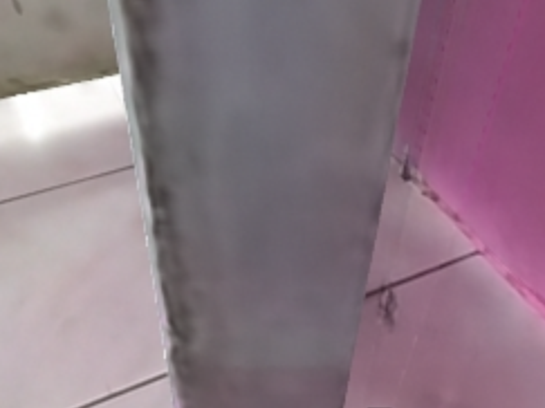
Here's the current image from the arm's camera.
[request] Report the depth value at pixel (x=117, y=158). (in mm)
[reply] 784 mm.
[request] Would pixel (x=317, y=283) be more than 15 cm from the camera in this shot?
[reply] No.
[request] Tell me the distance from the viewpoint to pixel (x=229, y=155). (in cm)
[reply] 8.5 cm.
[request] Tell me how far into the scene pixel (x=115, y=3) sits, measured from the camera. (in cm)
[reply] 6.9 cm.
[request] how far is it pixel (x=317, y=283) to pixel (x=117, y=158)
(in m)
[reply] 0.716 m.
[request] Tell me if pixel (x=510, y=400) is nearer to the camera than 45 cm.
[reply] No.
